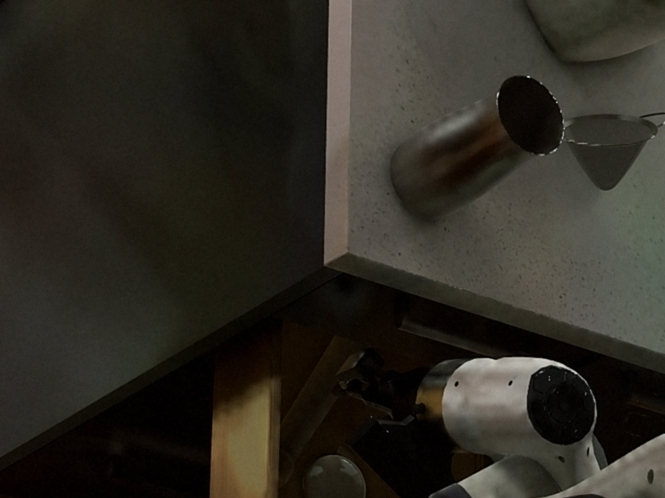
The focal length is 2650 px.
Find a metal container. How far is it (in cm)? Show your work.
Pixel: (444, 178)
Opposite edges: (397, 195), (555, 100)
Apparent size = sqrt((555 - 397)^2 + (195 - 100)^2) = 184 px
Actual size ≈ 17.3 cm
Distance from the camera = focal length * actual size / apparent size = 2650 * 17.3 / 184 = 249.2 cm
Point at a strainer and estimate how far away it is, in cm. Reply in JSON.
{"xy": [622, 136], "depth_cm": 262.8}
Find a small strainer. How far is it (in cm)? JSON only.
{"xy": [334, 491], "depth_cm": 268.2}
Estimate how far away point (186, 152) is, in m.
2.765
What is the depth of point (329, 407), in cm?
270.4
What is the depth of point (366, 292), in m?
2.535
